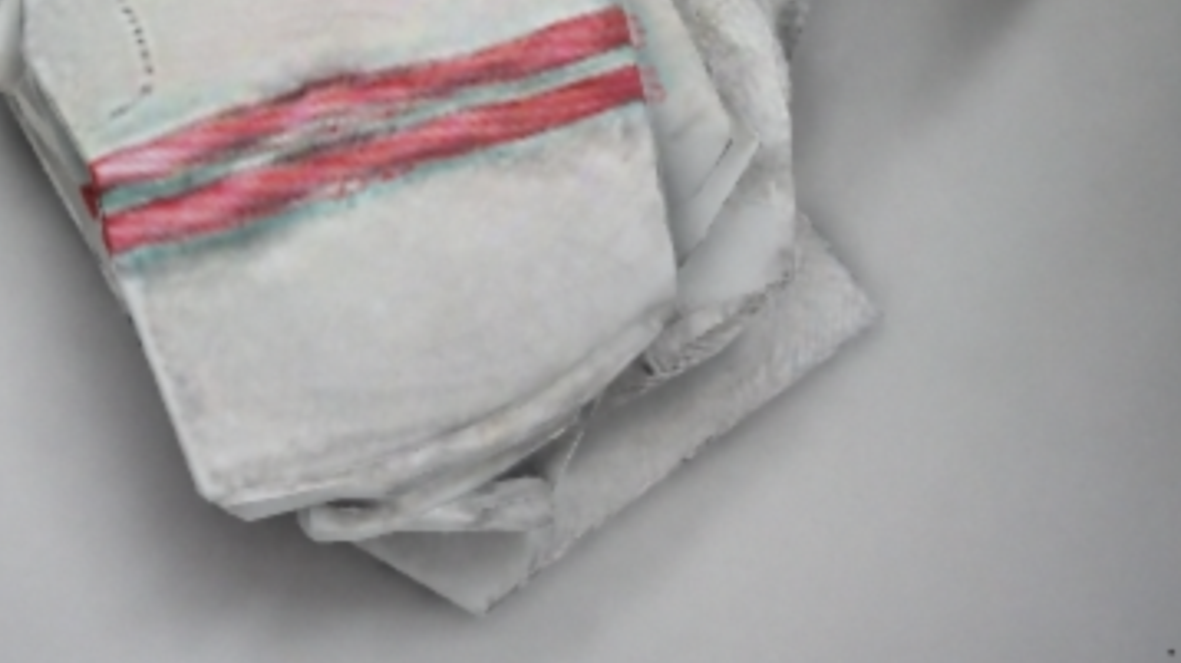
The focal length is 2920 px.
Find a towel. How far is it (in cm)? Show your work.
Position in the image: (486, 166)
Edges: (116, 273), (696, 33)
Size in the image = √((696 − 116)² + (273 − 33)²) = 628 px
Physical size ≈ 16.1 cm
Depth = focal length × physical size ÷ size in the image = 2920 × 16.1 ÷ 628 = 74.9 cm
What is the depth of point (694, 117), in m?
0.742
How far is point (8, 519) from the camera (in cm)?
80.8
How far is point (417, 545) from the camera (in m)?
0.798
